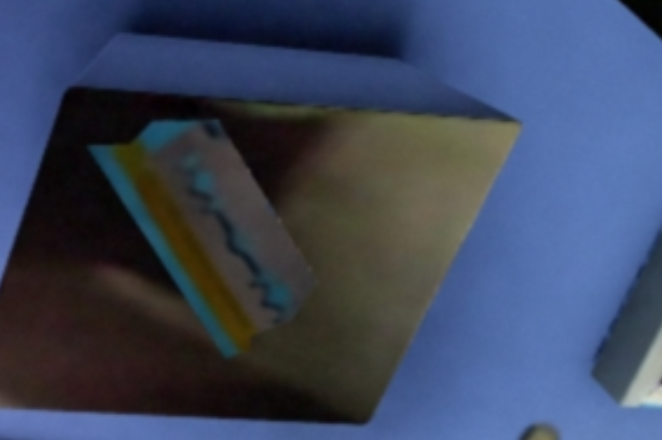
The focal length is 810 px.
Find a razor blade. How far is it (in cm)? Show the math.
Position in the image: (207, 202)
Edge pixels: (148, 126), (276, 325)
Size in pixels = √((276 − 148)² + (325 − 126)²) = 237 px
Actual size ≈ 4.4 cm
Depth = focal length × actual size / size in pixels = 810 × 4.4 / 237 = 15.0 cm
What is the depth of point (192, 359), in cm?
15.9
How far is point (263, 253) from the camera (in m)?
0.153
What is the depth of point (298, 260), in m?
0.155
